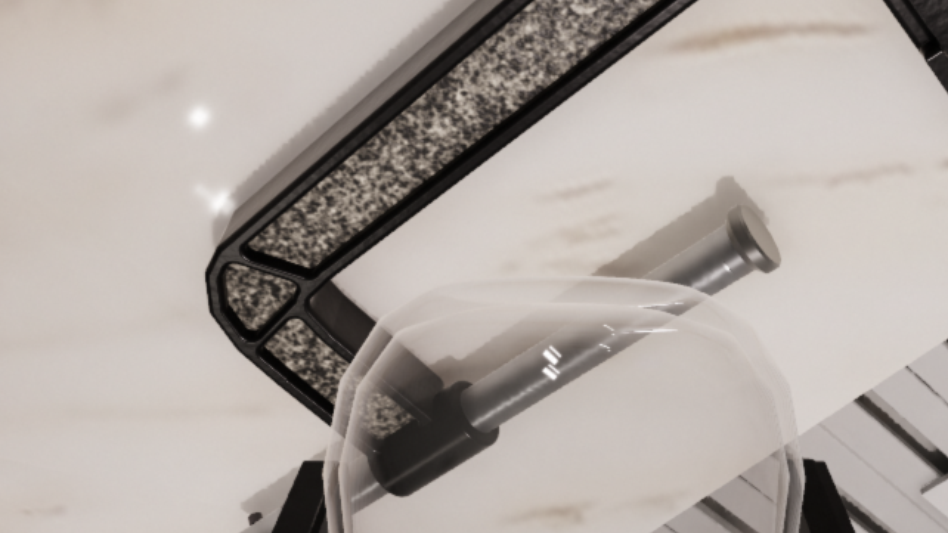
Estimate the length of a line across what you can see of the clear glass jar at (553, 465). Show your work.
Actual span ≈ 7.1 cm
Opposite edges: (323, 465), (802, 465)
Span in pixels = 802 - 323 = 479 px
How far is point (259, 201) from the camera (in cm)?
38.5
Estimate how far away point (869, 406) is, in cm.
48.5
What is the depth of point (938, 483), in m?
0.489
